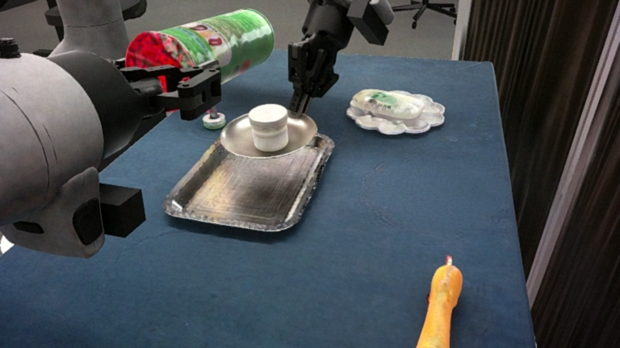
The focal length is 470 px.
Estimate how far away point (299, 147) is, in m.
0.66
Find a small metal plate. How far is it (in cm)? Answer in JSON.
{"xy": [237, 142], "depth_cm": 68.2}
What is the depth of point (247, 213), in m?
0.62
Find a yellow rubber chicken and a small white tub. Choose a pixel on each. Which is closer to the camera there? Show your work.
Yellow rubber chicken: at (438, 335), depth ~ 40.8 cm
Small white tub: at (272, 143), depth ~ 64.6 cm
Comparison: 40.8 < 64.6
Closer to the camera: yellow rubber chicken
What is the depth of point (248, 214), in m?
0.62
